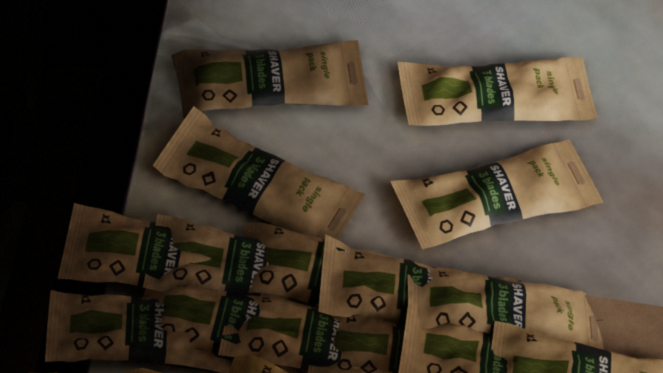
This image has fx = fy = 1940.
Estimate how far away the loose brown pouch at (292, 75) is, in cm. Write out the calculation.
Physical size ≈ 15.0 cm
Opposite edges: (178, 84), (362, 71)
Size in the image = √((362 - 178)² + (84 - 71)²) = 184 px
Distance from the camera = focal length × physical size / size in the image = 1940 × 15.0 / 184 = 158.2 cm
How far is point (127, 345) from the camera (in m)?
1.40
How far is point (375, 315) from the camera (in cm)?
141.6
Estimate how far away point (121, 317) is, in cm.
140.5
